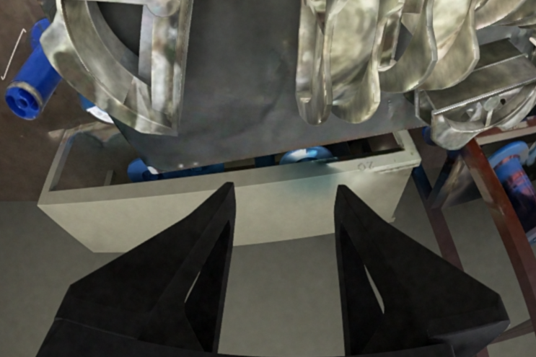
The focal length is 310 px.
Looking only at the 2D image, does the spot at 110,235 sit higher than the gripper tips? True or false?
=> False
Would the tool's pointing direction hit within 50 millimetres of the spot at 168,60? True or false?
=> False
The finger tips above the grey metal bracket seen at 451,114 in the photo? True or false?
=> False
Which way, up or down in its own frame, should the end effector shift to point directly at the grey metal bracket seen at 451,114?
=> Down
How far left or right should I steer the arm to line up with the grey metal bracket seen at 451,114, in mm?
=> Right: 135 millimetres
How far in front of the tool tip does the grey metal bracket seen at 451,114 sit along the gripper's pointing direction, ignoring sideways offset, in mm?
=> ~117 millimetres
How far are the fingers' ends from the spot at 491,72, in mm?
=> ~207 millimetres
